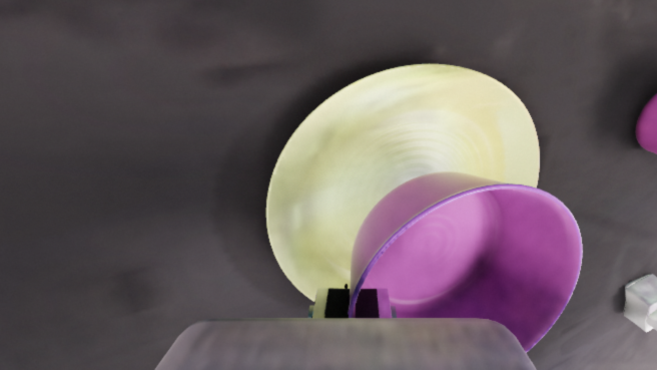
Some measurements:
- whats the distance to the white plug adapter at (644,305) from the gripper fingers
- Roughly 0.369 m.
